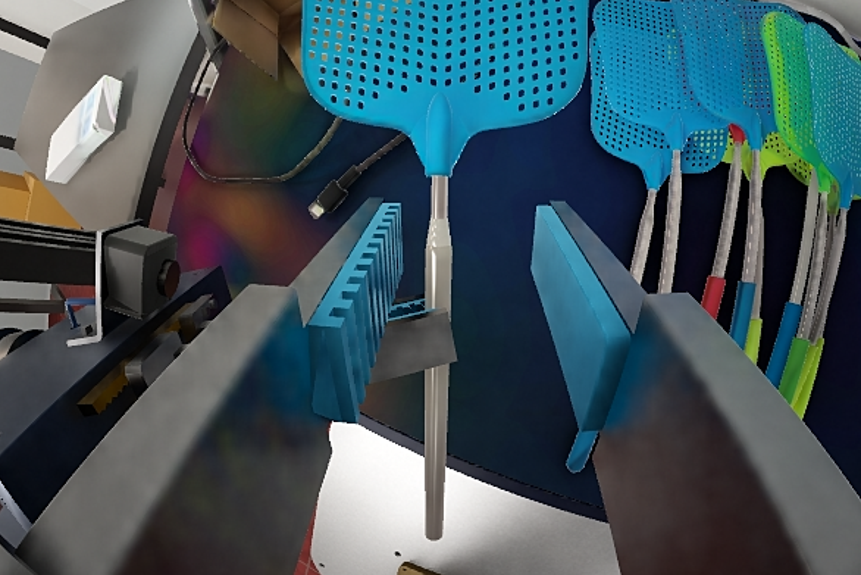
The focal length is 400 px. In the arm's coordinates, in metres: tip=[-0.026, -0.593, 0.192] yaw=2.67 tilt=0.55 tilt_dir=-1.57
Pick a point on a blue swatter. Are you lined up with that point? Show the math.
Blue swatter: pixel (755, 125)
Spot straight below the gripper: (534, 263)
Offset right in the picture ≈ 0.144 m
Offset up in the picture ≈ 0.078 m
Picture right, in the arm's axes = (cos(yaw), sin(yaw)) = (cos(2.67), sin(2.67)) = (-0.891, 0.454)
Picture up, in the arm's axes = (-sin(yaw), cos(yaw)) = (-0.454, -0.891)
Move = offset right * picture right + offset up * picture up = 0.144 * (-0.891, 0.454) + 0.078 * (-0.454, -0.891) = (-0.164, -0.004) m
Goal = tip + move = (-0.026, -0.593) + (-0.164, -0.004) = (-0.190, -0.597) m
Length of the move = sqrt((-0.164)^2 + (-0.004)^2) = 0.164 m
Lined up (within 0.02 m)? 0.164 >= 0.02, so no
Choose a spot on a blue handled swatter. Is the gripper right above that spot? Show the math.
Blue handled swatter: pixel (804, 261)
Spot straight below the gripper: (534, 263)
Offset right in the picture ≈ 0.177 m
Offset up in the picture ≈ -0.003 m
Picture right, in the arm's axes = (cos(yaw), sin(yaw)) = (cos(2.67), sin(2.67)) = (-0.891, 0.454)
Picture up, in the arm's axes = (-sin(yaw), cos(yaw)) = (-0.454, -0.891)
Move = offset right * picture right + offset up * picture up = 0.177 * (-0.891, 0.454) + (-0.003) * (-0.454, -0.891) = (-0.156, 0.083) m
Goal = tip + move = (-0.026, -0.593) + (-0.156, 0.083) = (-0.182, -0.510) m
Length of the move = sqrt((-0.156)^2 + 0.083^2) = 0.177 m
Lined up (within 0.02 m)? 0.177 >= 0.02, so no
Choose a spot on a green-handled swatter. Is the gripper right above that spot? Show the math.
Green-handled swatter: pixel (813, 280)
Spot straight below the gripper: (534, 263)
Offset right in the picture ≈ 0.178 m
Offset up in the picture ≈ -0.015 m
Picture right, in the arm's axes = (cos(yaw), sin(yaw)) = (cos(2.67), sin(2.67)) = (-0.891, 0.454)
Picture up, in the arm's axes = (-sin(yaw), cos(yaw)) = (-0.454, -0.891)
Move = offset right * picture right + offset up * picture up = 0.178 * (-0.891, 0.454) + (-0.015) * (-0.454, -0.891) = (-0.152, 0.094) m
Goal = tip + move = (-0.026, -0.593) + (-0.152, 0.094) = (-0.178, -0.499) m
Length of the move = sqrt((-0.152)^2 + 0.094^2) = 0.179 m
Lined up (within 0.02 m)? 0.179 >= 0.02, so no
